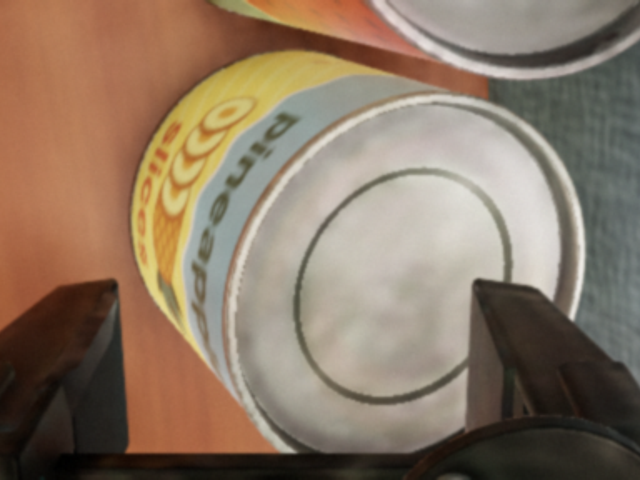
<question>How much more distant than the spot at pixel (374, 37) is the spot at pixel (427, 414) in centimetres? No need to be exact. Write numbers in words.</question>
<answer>four centimetres</answer>
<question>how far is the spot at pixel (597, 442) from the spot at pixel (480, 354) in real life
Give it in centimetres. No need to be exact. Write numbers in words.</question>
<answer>four centimetres</answer>
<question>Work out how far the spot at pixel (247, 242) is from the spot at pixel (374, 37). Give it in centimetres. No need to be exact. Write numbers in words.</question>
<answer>four centimetres</answer>
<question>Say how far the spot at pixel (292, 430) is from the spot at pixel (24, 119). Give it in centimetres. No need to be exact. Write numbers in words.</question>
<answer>seven centimetres</answer>
